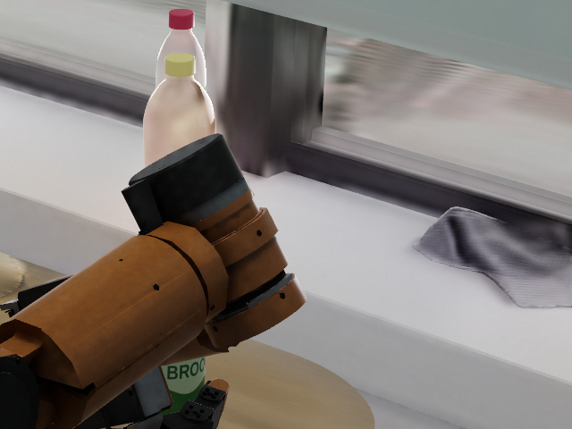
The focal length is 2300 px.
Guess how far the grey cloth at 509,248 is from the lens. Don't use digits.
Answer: Two hundred sixty-seven centimetres.
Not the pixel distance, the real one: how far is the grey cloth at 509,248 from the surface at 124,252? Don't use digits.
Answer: One hundred fourteen centimetres.
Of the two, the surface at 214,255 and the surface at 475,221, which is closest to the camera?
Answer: The surface at 214,255.
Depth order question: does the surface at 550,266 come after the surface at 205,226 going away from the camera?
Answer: Yes.
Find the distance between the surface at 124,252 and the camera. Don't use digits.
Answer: One hundred sixty centimetres.
